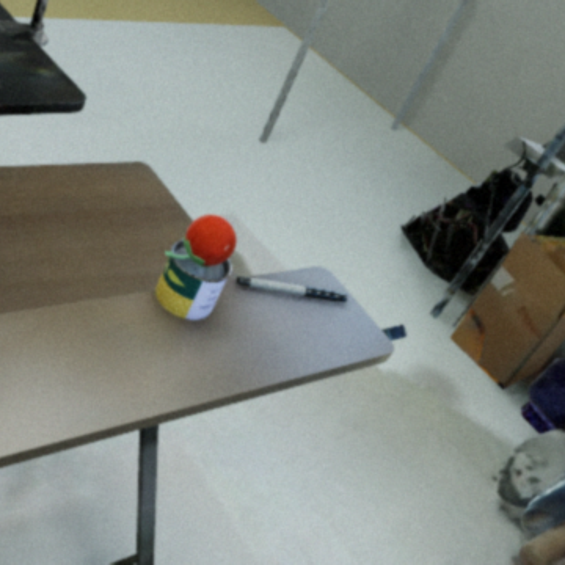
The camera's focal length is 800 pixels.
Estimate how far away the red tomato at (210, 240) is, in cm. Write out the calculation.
Actual size ≈ 5.3 cm
Endpoints: (192, 260), (228, 221)
Size in the image = sqrt((228 - 192)^2 + (260 - 221)^2) = 53 px
Depth = focal length * actual size / size in the image = 800 * 5.3 / 53 = 80.0 cm
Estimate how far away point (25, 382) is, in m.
0.688
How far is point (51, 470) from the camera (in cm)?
162.8
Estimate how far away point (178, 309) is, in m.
0.817
